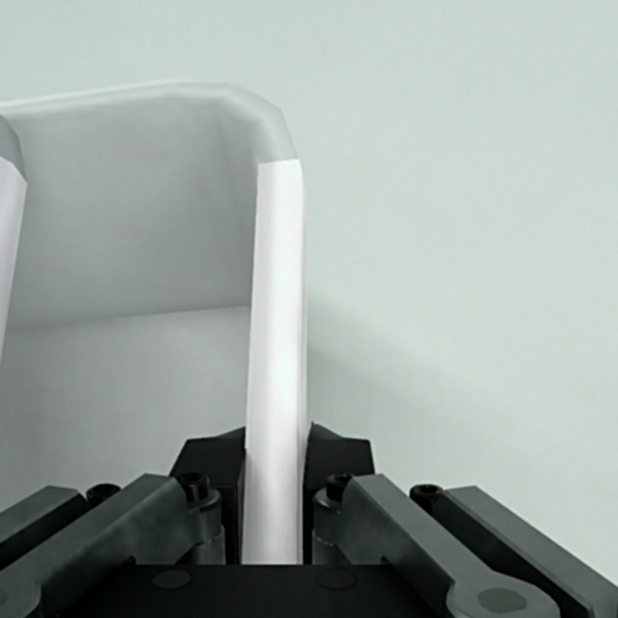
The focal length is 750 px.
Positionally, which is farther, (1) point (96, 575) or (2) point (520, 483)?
(2) point (520, 483)

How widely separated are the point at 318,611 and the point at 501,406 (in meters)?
0.166

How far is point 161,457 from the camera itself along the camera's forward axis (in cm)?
23.8

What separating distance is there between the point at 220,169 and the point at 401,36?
0.161m

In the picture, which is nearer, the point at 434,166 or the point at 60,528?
the point at 60,528

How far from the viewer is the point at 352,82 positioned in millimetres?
326

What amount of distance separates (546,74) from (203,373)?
186 mm

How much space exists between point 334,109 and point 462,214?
0.257 feet

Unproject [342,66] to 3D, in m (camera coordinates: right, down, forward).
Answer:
(0.015, -0.107, 0.332)

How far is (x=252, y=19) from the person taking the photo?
0.359 meters

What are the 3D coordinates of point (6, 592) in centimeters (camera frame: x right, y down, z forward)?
(-3.1, 2.9, 7.7)

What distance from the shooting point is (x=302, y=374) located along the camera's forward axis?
0.158 metres

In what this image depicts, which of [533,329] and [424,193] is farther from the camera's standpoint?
[424,193]

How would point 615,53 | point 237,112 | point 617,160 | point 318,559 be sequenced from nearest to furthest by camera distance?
point 318,559 < point 237,112 < point 617,160 < point 615,53

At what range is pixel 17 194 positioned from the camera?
0.615 ft

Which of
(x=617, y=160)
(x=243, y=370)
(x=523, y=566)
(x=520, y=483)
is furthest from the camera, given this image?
(x=617, y=160)

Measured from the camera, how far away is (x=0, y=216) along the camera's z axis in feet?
0.583

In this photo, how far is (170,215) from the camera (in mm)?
230

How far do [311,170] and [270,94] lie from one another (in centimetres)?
5.0

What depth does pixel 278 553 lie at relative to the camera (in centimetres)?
13.4

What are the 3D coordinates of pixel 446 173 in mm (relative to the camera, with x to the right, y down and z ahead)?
(53, -52, 291)

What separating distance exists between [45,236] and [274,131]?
9.3cm

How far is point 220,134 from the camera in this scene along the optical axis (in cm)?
20.3
